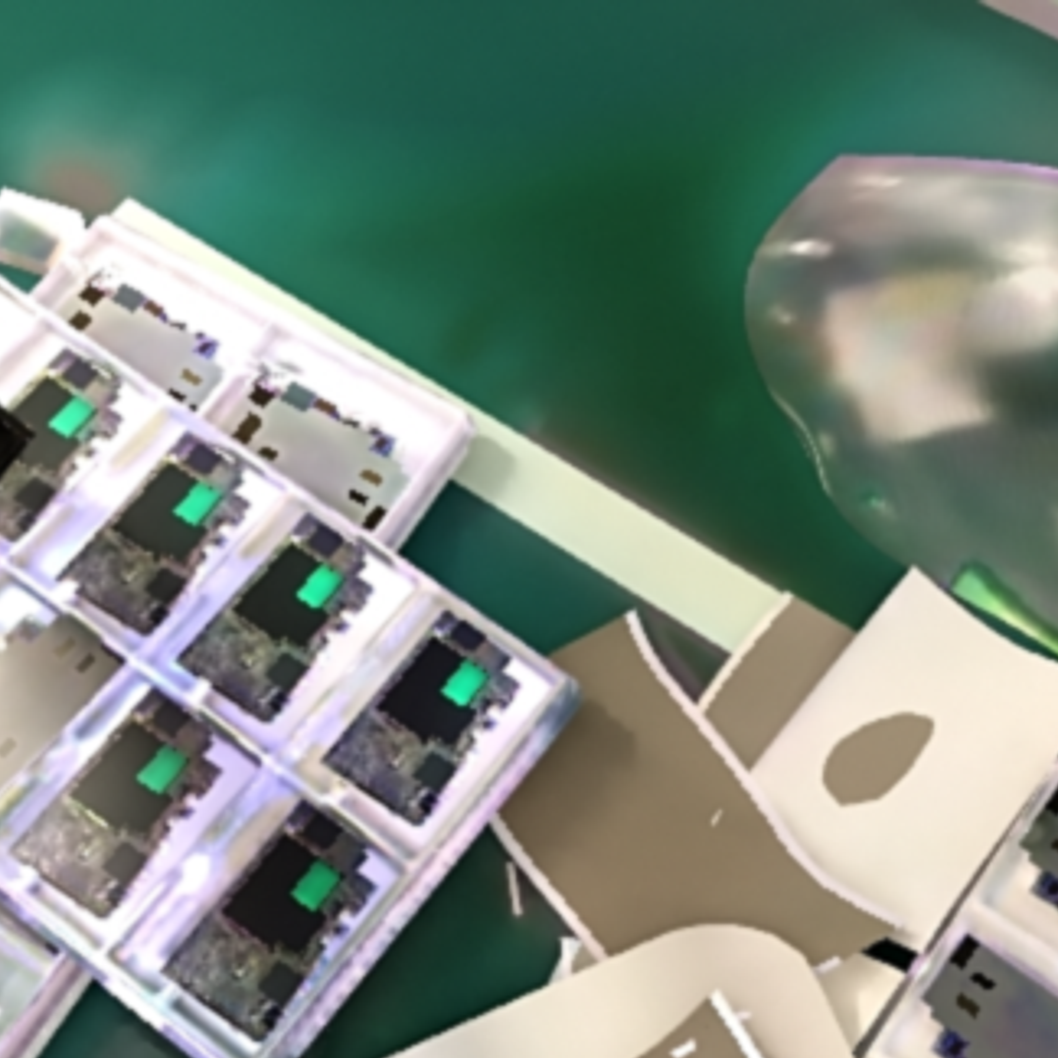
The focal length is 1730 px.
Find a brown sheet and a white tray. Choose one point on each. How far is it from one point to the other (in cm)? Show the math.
Brown sheet: pixel (765, 680), depth ≈ 80.7 cm
White tray: pixel (422, 432), depth ≈ 83.7 cm
Gap across the image ≈ 20.2 cm
Depth gap = 83.7 - 80.7 = 3.0 cm
Total distance = √(gap across the image² + depth gap²) = √(20.2² + 3.0²) = 20.4 cm
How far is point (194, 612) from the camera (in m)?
0.776
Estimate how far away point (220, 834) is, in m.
0.733
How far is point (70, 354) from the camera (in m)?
0.829
